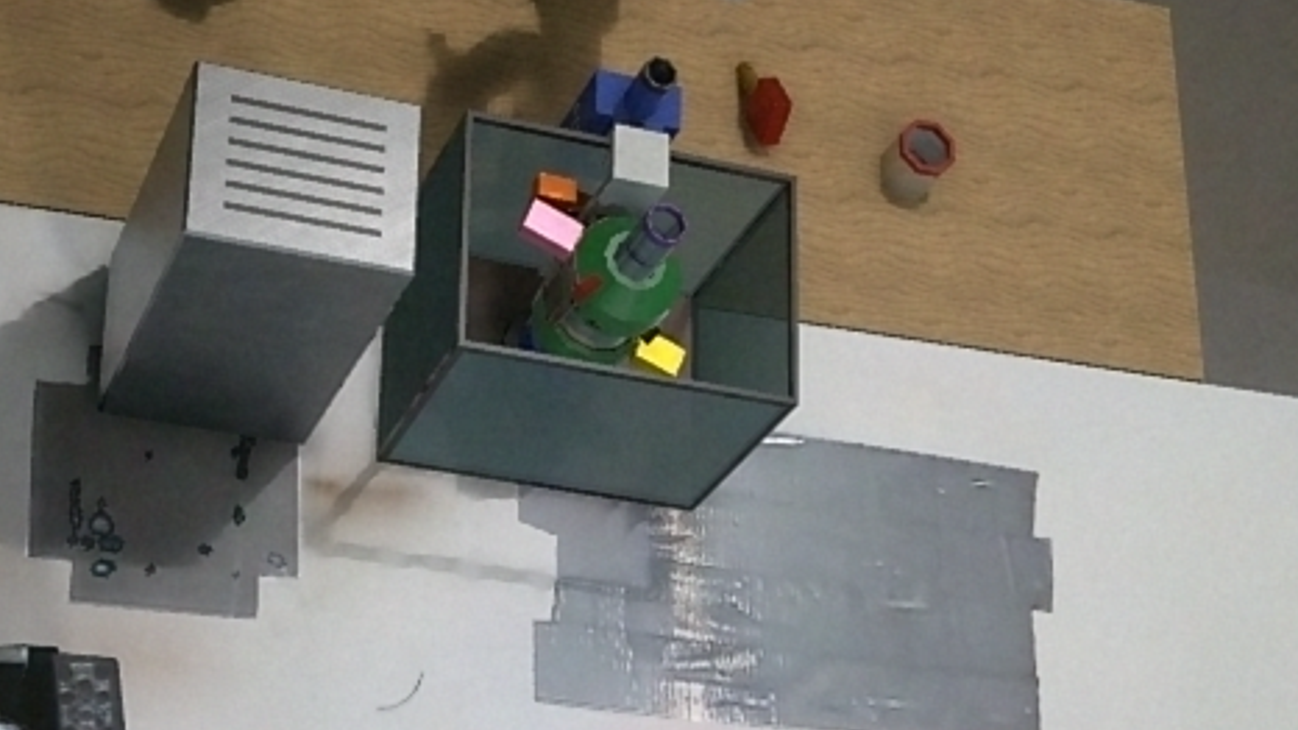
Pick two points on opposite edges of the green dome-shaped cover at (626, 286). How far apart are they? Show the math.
Real span ≈ 6.1 cm
Edges: (577, 244), (662, 317)
Span in pixels = √((662 − 577)² + (317 − 244)²) = 112 px
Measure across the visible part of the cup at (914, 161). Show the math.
Real span ≈ 5.0 cm
Edges: (888, 187), (945, 131)
Span in pixels = √((945 − 888)² + (187 − 131)²) = 80 px
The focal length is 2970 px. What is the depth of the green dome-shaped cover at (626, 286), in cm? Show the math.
Depth = focal length × real span ÷ span in pixels = 2970 × 6.1 ÷ 112 = 161.8 cm
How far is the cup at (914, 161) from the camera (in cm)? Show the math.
Depth = focal length × real span ÷ span in pixels = 2970 × 5.0 ÷ 80 = 185.6 cm
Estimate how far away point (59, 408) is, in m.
1.63
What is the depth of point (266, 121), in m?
1.48
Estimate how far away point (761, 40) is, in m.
1.89
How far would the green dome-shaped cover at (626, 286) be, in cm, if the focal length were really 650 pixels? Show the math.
Depth = focal length × real span ÷ span in pixels = 650 × 6.1 ÷ 112 = 35.4 cm
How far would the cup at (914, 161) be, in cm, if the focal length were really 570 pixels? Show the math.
Depth = focal length × real span ÷ span in pixels = 570 × 5.0 ÷ 80 = 35.6 cm
